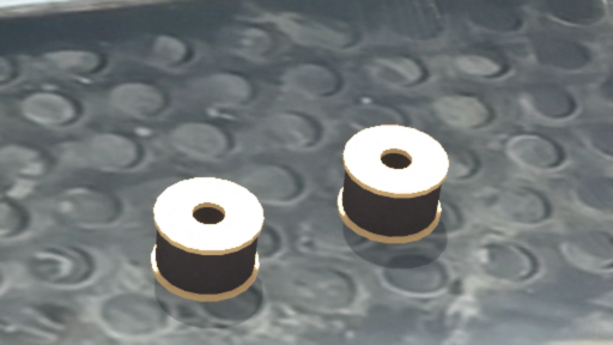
Camera distance of the short flanged cylinder at (193, 244), in cm? Roughly is fine. -> About 53 cm
Distance of point (395, 231) from the lens, in cm? Roughly is fine. -> About 56 cm
how far point (165, 192) from point (178, 286)
Give it in cm. Roughly is fine. -> About 2 cm
